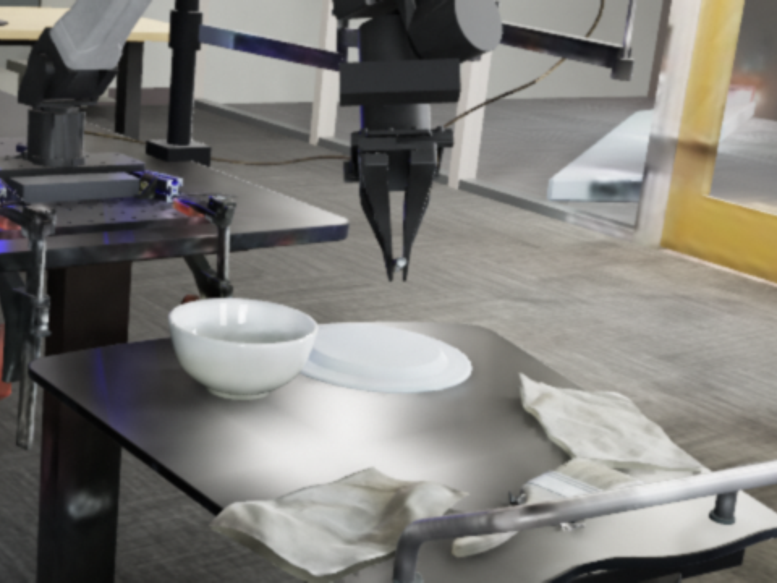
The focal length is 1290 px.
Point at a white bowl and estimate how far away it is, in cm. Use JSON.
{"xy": [216, 334], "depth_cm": 118.7}
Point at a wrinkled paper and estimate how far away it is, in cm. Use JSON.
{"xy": [612, 417], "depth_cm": 114.2}
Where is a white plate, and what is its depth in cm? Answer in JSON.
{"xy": [423, 366], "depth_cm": 121.1}
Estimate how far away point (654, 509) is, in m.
0.975
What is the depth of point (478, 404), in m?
1.163
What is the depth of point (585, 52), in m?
1.398
